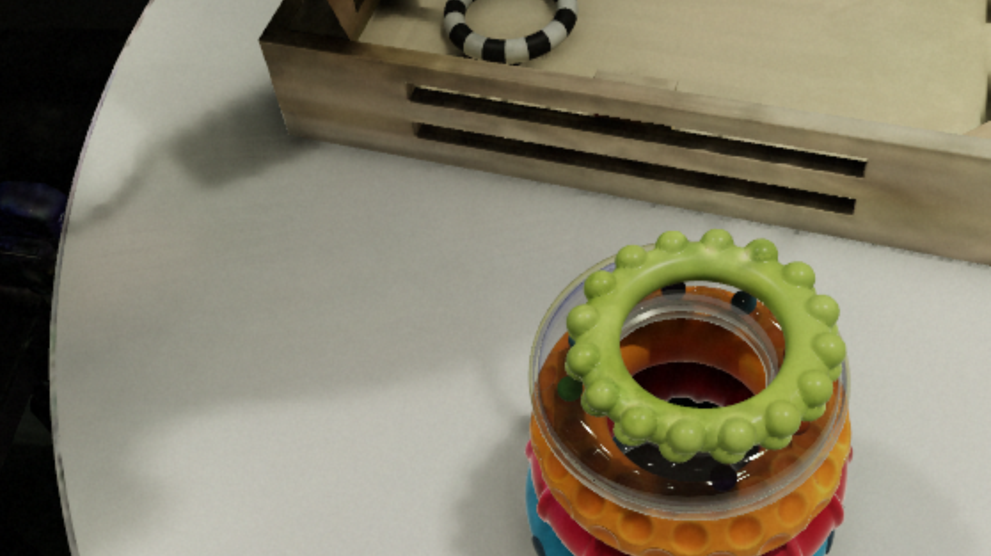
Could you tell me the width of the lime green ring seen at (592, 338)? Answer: Approx. 0.065 meters
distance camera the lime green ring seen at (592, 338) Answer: Approx. 0.285 meters
